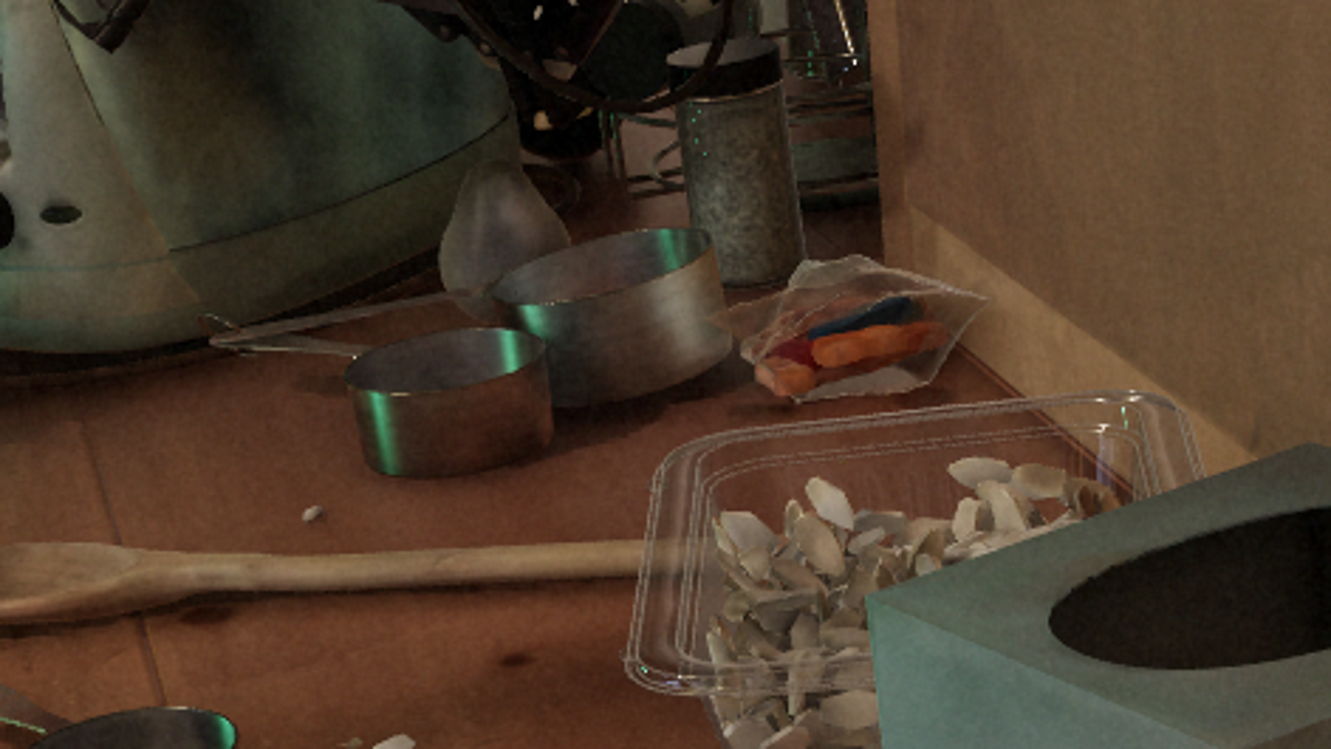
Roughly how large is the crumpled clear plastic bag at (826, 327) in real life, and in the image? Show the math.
Physical size ≈ 8.3 cm
Edge pixels: (734, 336), (974, 315)
Apparent size = √((974 - 734)² + (336 - 315)²) = 241 px
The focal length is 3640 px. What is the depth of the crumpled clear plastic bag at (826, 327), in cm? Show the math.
Distance from the camera = focal length × physical size / apparent size = 3640 × 8.3 / 241 = 125.4 cm
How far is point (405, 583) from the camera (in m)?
1.14
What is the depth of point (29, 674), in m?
1.13
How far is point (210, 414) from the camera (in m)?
1.37
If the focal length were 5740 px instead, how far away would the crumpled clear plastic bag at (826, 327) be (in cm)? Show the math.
Distance from the camera = focal length × physical size / apparent size = 5740 × 8.3 / 241 = 197.7 cm
